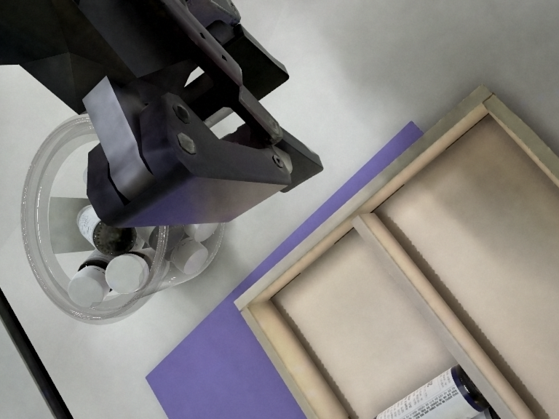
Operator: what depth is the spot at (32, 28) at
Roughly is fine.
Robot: Around 10 centimeters.
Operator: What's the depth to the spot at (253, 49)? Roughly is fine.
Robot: The spot at (253, 49) sits about 20 centimeters away.
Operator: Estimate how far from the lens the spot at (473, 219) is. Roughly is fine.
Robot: 25 centimeters.
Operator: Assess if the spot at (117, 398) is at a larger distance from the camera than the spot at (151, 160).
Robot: Yes
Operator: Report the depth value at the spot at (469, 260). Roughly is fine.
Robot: It's about 25 centimeters away.
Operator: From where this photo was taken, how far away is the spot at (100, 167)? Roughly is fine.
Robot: It's 12 centimeters away.
